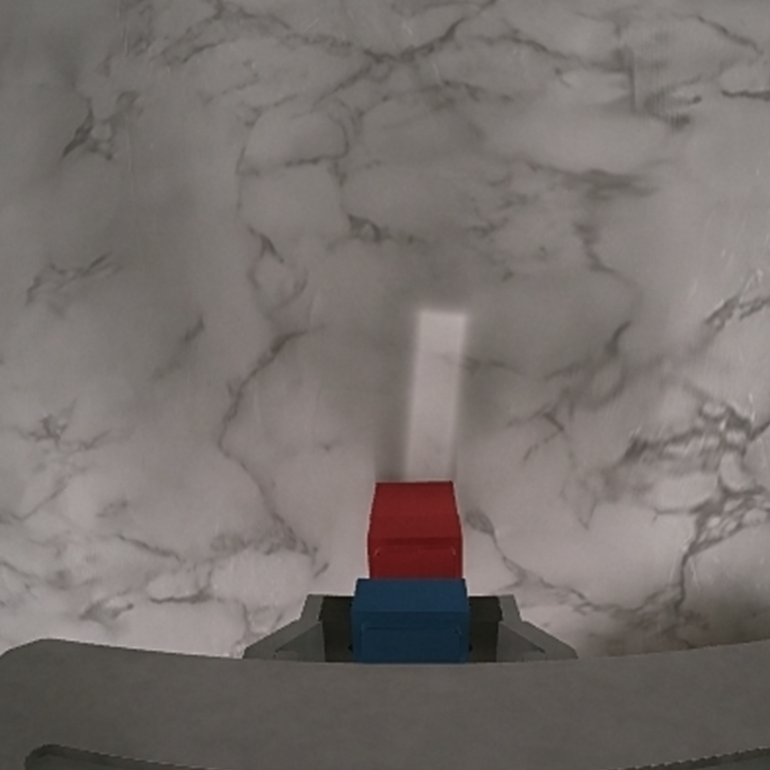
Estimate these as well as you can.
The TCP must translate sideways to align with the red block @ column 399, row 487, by 0.5 centimeters left.
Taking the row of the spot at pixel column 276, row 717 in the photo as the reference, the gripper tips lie above it.
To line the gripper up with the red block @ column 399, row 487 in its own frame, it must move 1.3 centimeters up.
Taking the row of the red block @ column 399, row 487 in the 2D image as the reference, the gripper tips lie below it.
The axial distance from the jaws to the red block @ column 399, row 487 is 7.6 centimeters.
